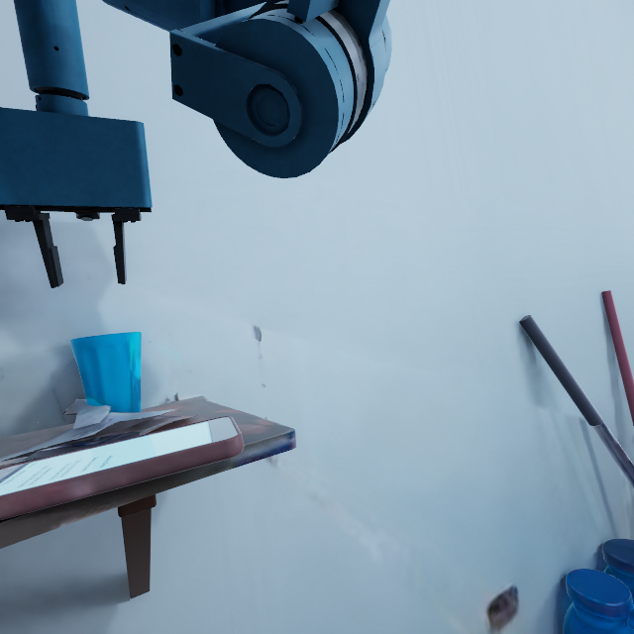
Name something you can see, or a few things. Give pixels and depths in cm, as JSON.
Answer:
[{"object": "paper scrap", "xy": [84, 411], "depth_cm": 38.6}, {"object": "smartphone", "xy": [39, 481], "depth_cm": 19.0}, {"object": "blue plastic cup", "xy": [98, 366], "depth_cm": 39.1}, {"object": "grey mop", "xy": [536, 331], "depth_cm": 86.6}, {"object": "crumpled paper slips", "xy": [111, 419], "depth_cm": 37.0}, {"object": "dark red rod", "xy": [624, 369], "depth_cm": 105.8}]

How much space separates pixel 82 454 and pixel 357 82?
0.279 metres

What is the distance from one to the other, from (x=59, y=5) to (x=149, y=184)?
15.7 cm

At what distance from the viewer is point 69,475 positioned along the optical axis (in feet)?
0.629

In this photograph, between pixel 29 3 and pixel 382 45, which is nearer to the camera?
pixel 382 45

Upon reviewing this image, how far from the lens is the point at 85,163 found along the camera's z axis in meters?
0.354

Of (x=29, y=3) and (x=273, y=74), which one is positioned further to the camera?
(x=29, y=3)

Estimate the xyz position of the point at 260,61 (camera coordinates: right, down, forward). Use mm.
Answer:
(-27, -122, 174)

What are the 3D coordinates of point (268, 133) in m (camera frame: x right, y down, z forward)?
(-0.026, -0.100, 0.197)

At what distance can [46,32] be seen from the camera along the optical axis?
31.7cm

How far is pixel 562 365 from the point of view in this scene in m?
0.862

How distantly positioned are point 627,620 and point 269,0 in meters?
1.186

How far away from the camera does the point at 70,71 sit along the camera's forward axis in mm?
334

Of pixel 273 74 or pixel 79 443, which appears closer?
pixel 273 74

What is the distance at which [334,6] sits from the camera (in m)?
0.189

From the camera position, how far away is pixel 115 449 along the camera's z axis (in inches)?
9.23

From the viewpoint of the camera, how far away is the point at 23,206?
349 millimetres

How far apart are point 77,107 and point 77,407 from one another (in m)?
0.306
